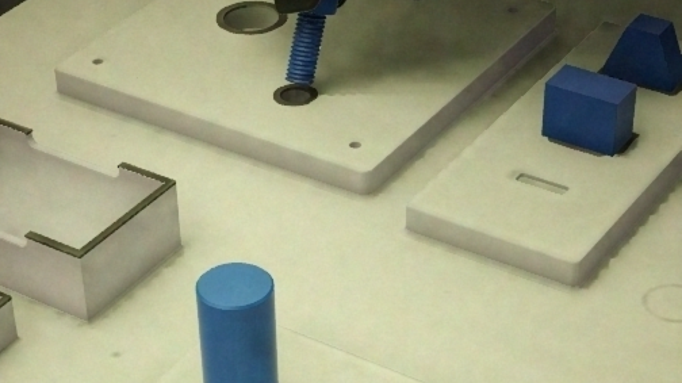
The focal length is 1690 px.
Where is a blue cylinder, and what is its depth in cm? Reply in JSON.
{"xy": [221, 301], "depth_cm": 33.9}
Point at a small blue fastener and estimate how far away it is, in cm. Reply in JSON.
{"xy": [305, 65], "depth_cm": 47.1}
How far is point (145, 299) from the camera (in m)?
0.424
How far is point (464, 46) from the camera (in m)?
0.498
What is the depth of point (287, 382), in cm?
37.5
